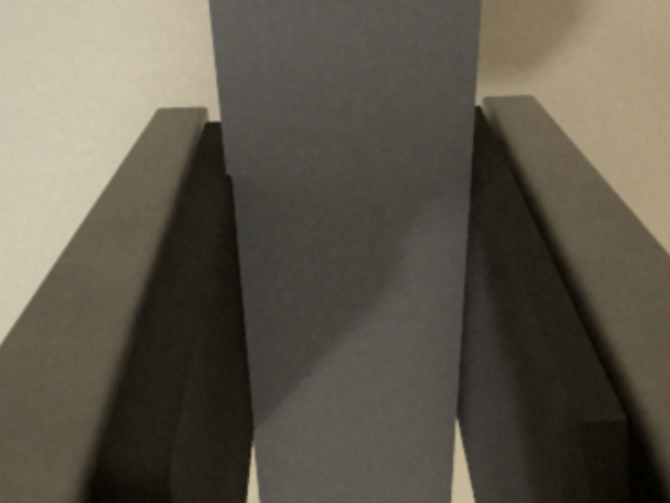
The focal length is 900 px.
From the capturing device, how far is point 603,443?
0.121 ft

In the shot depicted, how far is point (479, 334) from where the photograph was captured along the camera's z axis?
6.1 centimetres

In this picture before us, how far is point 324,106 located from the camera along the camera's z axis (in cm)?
5.9

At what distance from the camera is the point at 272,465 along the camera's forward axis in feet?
0.244

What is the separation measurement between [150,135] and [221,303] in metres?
0.018

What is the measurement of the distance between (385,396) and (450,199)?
0.018m

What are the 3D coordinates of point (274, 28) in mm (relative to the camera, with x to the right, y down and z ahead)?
(-4, -14, 57)

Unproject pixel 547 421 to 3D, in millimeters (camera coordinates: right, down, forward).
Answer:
(10, 8, 42)

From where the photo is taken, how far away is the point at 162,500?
0.037 m

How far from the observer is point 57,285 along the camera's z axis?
47 millimetres

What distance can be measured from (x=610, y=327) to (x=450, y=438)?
3.3 cm

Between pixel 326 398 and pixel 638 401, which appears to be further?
pixel 326 398

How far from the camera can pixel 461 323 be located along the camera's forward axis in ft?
0.222

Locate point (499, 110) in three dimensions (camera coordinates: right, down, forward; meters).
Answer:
(0.013, -0.011, 0.069)

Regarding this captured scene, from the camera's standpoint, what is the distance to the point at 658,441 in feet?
0.117

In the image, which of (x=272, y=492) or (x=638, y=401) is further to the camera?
(x=272, y=492)

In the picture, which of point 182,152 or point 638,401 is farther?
point 182,152

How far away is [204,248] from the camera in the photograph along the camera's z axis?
5.2cm

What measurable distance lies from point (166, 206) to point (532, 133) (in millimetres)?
27

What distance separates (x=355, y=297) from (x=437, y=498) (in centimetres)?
2.1
